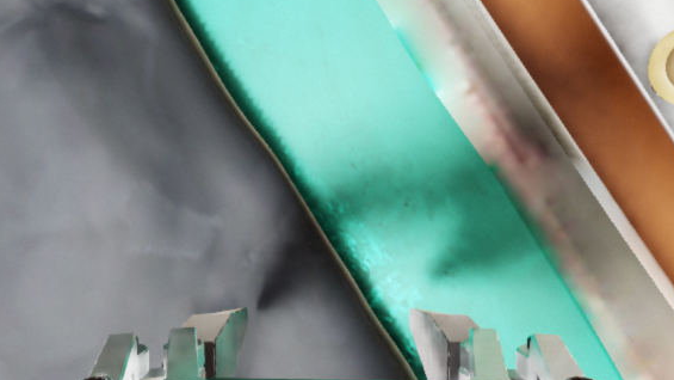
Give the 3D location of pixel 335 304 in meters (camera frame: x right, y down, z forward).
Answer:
(-0.001, 0.044, 0.207)

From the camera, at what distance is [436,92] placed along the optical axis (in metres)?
0.223

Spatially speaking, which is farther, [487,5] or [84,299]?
[487,5]

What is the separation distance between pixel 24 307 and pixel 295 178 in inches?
4.69

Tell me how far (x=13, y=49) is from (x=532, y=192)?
0.210m

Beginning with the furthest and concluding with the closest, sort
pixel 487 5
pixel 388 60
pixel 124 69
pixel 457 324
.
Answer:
pixel 487 5 → pixel 388 60 → pixel 124 69 → pixel 457 324

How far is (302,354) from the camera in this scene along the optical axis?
204 mm

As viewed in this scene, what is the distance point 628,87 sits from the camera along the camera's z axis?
292 millimetres

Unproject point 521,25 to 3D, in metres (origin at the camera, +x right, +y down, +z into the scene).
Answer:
(0.102, -0.090, 0.299)

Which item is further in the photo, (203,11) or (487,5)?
(487,5)

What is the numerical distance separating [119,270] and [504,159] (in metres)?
0.158

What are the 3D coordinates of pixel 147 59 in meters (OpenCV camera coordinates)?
(-0.073, -0.050, 0.204)

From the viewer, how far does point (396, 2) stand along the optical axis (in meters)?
0.221

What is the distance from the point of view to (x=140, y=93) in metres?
0.199

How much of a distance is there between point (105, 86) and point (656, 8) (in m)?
0.427

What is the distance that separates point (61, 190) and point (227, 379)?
12.6 centimetres

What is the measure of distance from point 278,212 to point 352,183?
0.123ft

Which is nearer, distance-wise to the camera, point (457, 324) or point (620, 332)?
point (457, 324)

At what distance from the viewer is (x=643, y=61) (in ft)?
1.479

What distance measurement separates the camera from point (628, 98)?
11.52 inches

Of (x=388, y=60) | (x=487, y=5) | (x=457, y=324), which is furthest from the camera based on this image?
(x=487, y=5)

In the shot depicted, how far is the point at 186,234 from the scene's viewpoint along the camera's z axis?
0.670 ft

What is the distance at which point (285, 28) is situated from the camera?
228mm
